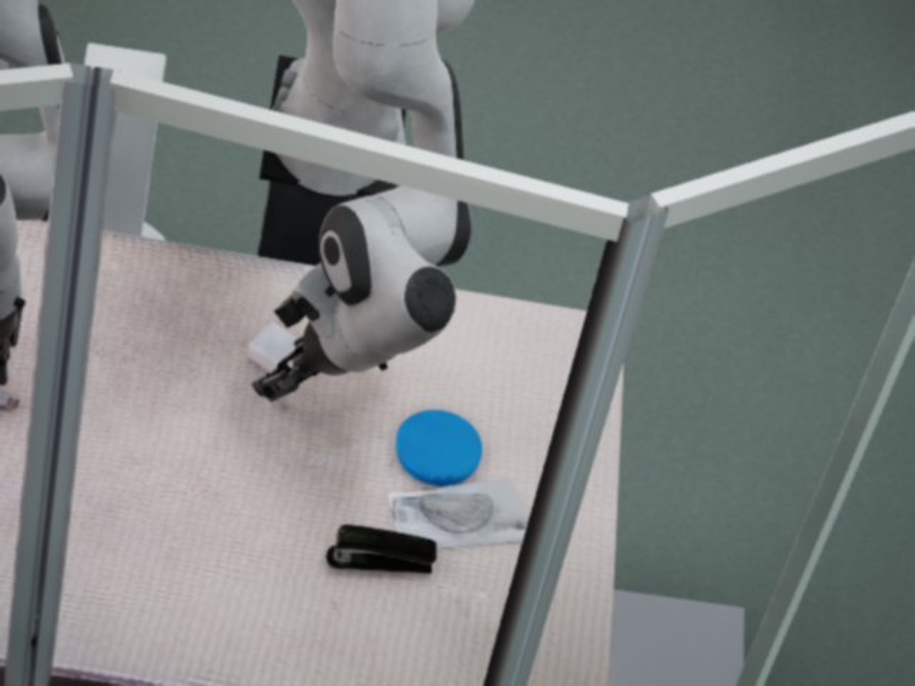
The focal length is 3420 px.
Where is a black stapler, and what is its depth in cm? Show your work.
Position in the image: (393, 546)
Edge pixels: (334, 545), (437, 553)
Size in pixels = sqrt((437 - 334)^2 + (553 - 545)^2) = 103 px
True size: about 12.0 cm
Distance = focal length * true size / size in pixels = 3420 * 12.0 / 103 = 398.4 cm
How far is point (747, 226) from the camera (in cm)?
533.3
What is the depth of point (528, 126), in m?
5.388
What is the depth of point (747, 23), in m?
5.603
